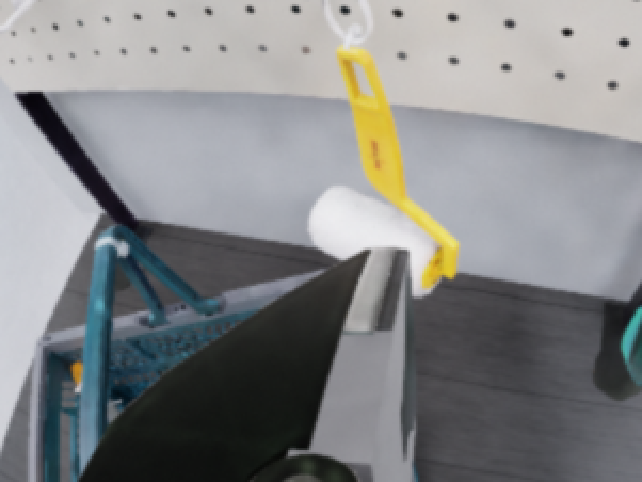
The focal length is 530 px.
> Of the two, the blue crate at column 131, row 329 and the paint roller at column 331, row 227, which one is farther back?
The blue crate.
> Give me the range from the camera to the spot at pixel column 589, row 363. (in millimetres) Write numbers in words.
Four hundred forty-seven millimetres.
> depth of the spot at pixel column 600, row 116
(in millimetres) Write numbers in words.
Two hundred sixty-two millimetres.
> What is the distance between the camera and the spot at pixel column 146, row 171? (in millimetres) Write numbers in words.
Five hundred sixty-one millimetres.
> Estimate the camera's range to the spot at pixel column 86, row 427. (in millimetres) Write numbers in words.
Two hundred forty-three millimetres.
> Tell me the distance from the camera to the spot at pixel column 361, row 265. (in millimetres) Write numbers in words.
Sixty-three millimetres.
> Which is the more distant of the spot at pixel column 404, row 35 and the spot at pixel column 423, row 318?
The spot at pixel column 423, row 318.
